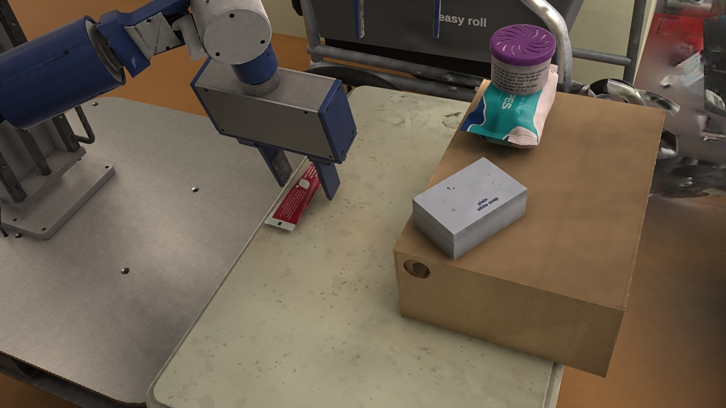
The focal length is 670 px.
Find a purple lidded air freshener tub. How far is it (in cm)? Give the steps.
Location: (536, 80)
Endpoints: (491, 74), (547, 77)
Span in pixels = √((547 − 491)² + (77 − 74)²) = 56 px
True span ≈ 5.5 cm
Distance = focal length × true span / span in pixels = 670 × 5.5 / 56 = 65.8 cm
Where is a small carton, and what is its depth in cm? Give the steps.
Location: (497, 195)
Endpoints: (425, 234), (512, 178)
Span in pixels = √((512 − 425)² + (234 − 178)²) = 103 px
True span ≈ 9.4 cm
Distance = focal length × true span / span in pixels = 670 × 9.4 / 103 = 61.1 cm
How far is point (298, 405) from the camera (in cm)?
62.5
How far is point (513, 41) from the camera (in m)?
0.65
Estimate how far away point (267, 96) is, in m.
0.65
